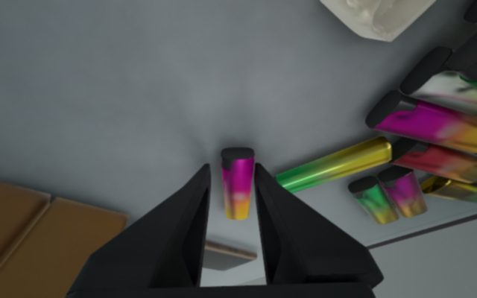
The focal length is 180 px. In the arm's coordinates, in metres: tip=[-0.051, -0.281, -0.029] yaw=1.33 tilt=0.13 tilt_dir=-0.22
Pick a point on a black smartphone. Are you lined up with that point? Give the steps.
Black smartphone: at (215, 257)
Where the gripper would land: (232, 164)
Offset right in the image ≈ -0.025 m
Offset up in the image ≈ -0.166 m
Image right, in the arm's axes = (cos(yaw), sin(yaw)) = (cos(1.33), sin(1.33)) = (0.238, 0.971)
Image up, in the arm's axes = (-sin(yaw), cos(yaw)) = (-0.971, 0.238)
Move = offset right * image right + offset up * image up = -0.025 * (0.238, 0.971) + (-0.166) * (-0.971, 0.238) = (0.155, -0.064) m
Target = tip + move = (-0.051, -0.281) + (0.155, -0.064) = (0.104, -0.345) m
Distance to move = sqrt(0.155^2 + (-0.064)^2) = 0.168 m
Lined up (within 0.02 m)? 0.168 >= 0.02, so no
